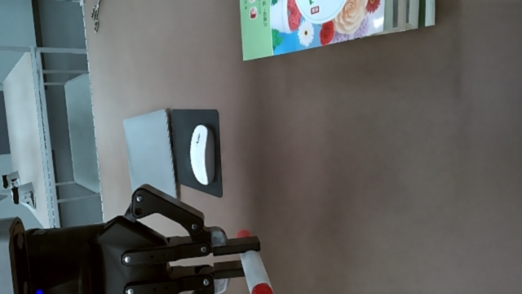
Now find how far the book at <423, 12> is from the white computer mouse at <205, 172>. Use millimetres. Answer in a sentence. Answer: Taking depth into account, the white computer mouse at <205, 172> and the book at <423, 12> are 477 millimetres apart.
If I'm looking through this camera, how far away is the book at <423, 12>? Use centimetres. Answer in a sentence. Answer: The depth of the book at <423, 12> is 38.4 centimetres.
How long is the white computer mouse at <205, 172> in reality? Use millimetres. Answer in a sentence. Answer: The object referred to as the white computer mouse at <205, 172> is roughly 111 millimetres long.
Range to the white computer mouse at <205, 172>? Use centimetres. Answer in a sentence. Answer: The distance from the camera to the white computer mouse at <205, 172> is 75.0 centimetres.
